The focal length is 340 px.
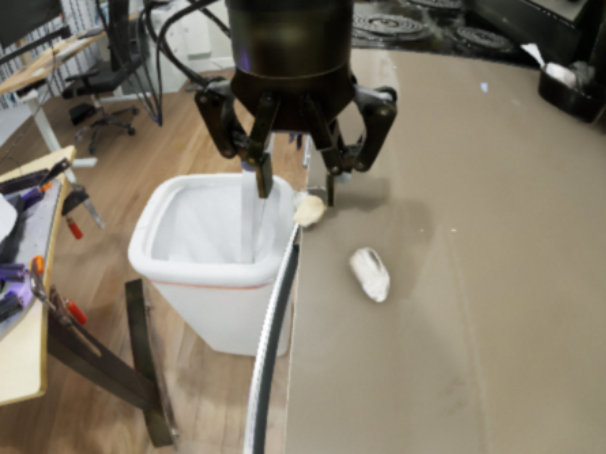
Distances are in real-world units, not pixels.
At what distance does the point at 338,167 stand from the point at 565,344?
22.7 centimetres

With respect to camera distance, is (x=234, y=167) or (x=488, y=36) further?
(x=234, y=167)

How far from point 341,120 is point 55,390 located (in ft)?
4.71

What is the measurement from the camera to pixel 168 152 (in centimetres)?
195.1

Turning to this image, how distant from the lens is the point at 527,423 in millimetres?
167

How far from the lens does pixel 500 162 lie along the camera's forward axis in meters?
0.34

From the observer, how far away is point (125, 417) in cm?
96.5

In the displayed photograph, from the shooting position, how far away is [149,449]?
2.942ft

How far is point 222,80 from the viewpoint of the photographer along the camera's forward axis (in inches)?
8.91

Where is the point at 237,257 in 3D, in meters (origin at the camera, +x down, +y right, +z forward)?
(0.096, -0.205, 1.055)

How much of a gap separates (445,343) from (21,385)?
571mm

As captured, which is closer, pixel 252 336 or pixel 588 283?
pixel 588 283

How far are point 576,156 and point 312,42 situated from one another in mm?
412

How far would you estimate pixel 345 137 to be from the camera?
379 mm

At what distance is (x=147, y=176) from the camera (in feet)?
5.96

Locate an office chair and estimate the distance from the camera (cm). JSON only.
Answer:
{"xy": [110, 82], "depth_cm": 167.0}

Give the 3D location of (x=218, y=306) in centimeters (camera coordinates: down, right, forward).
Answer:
(19.4, -20.7, 80.2)

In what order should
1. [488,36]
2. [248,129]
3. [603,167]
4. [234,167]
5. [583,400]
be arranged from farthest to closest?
[248,129]
[234,167]
[488,36]
[603,167]
[583,400]

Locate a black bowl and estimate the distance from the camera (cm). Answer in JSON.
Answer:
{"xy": [567, 98], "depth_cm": 40.8}
